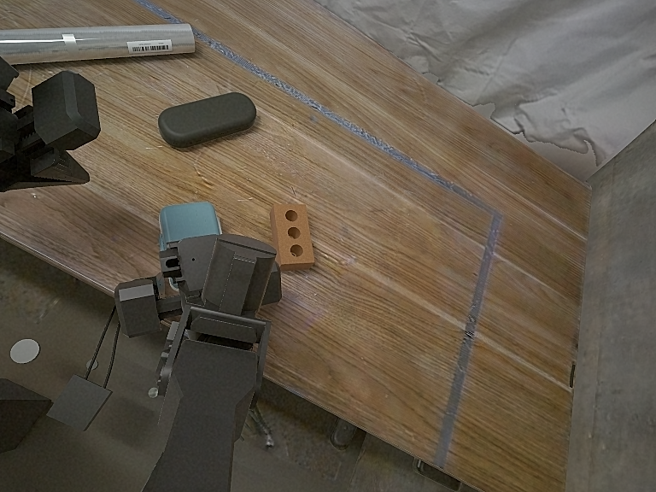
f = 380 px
Nearer to camera: pixel (529,307), or the brown brick at (295,224)? Reply in plain English.
That's the brown brick at (295,224).
Depth to the black glasses case at (203,128), please. No need to be exact. Reply in plain English.
The depth is 0.59m.
which is deeper pixel (278,443) or pixel (272,377)
Reply in plain English.
My answer is pixel (278,443).
Pixel (295,403) closer than pixel (494,342)?
no
Please compute the straight-line distance between the black glasses case at (203,128) and the brown brick at (295,224). No need to be exact. Reply in plain English.
0.21m
Could you check which is nearer to the camera, pixel (382,401) or pixel (465,325)? Reply in plain English.
It's pixel (382,401).
Please estimate how far pixel (295,403) lies from pixel (465,325). No need to be exact. Reply in plain English.
About 0.88m, straight-line.
Measure how far pixel (272,377) and pixel (382,401) are from each other. No need to be exact. Reply in plain English.
Estimated: 0.17m.
